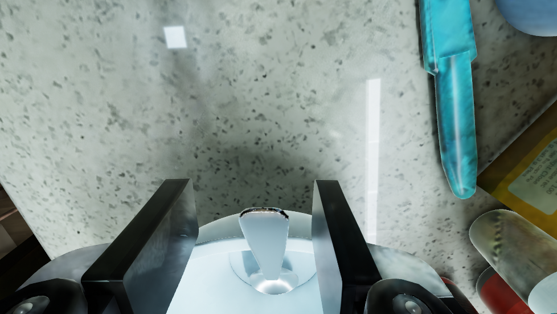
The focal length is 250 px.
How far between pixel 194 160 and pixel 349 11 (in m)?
0.133

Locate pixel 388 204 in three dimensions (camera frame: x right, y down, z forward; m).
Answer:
(0.082, 0.035, 0.186)

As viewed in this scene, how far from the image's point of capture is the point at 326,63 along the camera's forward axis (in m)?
0.147

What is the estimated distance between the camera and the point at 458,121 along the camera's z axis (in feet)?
0.480

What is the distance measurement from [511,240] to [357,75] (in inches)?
5.71

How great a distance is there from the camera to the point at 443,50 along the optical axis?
0.444 ft

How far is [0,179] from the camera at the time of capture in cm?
18.3

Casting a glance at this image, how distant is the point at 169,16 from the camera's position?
0.138 meters

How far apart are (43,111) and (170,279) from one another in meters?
0.173

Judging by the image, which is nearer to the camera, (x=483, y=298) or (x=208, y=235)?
(x=208, y=235)

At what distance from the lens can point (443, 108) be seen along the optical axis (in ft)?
0.479

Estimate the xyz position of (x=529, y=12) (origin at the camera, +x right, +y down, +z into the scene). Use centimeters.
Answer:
(12.3, -7.1, 12.1)

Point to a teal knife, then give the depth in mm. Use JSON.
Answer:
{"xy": [449, 80], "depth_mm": 138}

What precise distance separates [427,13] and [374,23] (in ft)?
0.084

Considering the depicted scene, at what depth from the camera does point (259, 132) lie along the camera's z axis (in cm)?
16.4

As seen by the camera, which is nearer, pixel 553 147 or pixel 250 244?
pixel 250 244

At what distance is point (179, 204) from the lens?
64 mm

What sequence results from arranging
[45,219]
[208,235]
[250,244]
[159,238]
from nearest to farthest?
[159,238] → [250,244] → [208,235] → [45,219]
